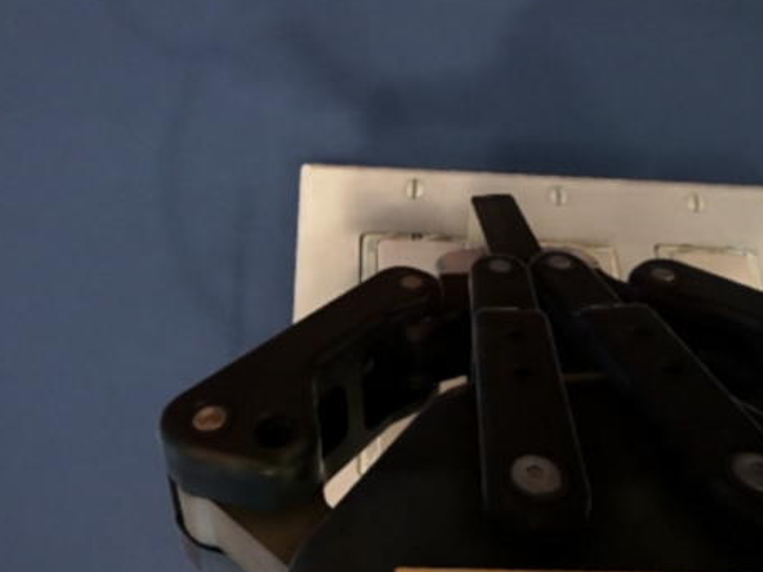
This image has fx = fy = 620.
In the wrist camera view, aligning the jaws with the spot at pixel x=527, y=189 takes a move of 1.7 centimetres to the right and 0.1 centimetres up.
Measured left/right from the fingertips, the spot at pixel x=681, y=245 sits 6.5 centimetres to the right.
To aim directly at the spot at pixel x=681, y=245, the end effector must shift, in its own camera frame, down.
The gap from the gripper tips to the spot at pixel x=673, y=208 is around 7.1 centimetres.
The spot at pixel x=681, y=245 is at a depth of 19.3 centimetres.
